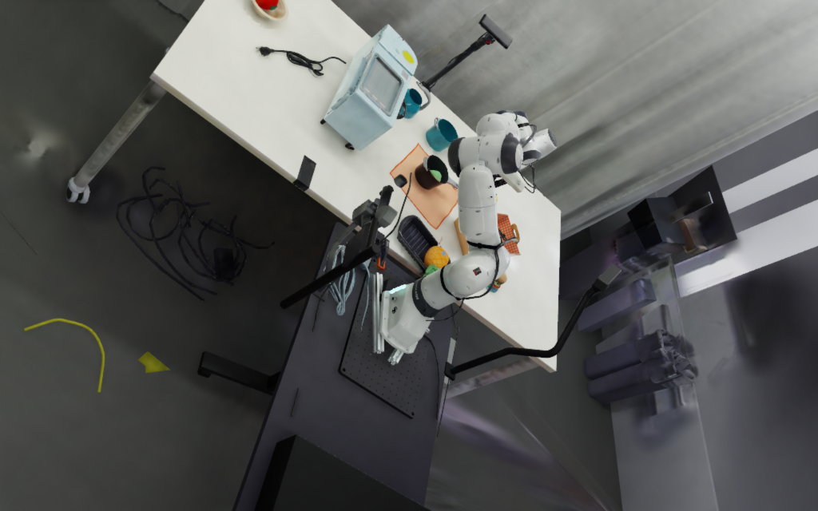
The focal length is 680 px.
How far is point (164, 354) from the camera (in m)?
2.473
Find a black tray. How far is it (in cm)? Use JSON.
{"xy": [414, 236], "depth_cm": 245.3}
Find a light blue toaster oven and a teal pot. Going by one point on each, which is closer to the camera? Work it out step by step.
Light blue toaster oven: at (346, 116), depth ≈ 228.4 cm
Teal pot: at (434, 135), depth ≈ 272.3 cm
Compare the depths: 228.4 < 272.3
Answer: light blue toaster oven
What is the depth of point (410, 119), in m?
2.738
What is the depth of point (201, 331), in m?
2.615
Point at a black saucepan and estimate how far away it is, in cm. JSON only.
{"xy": [424, 179], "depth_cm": 256.5}
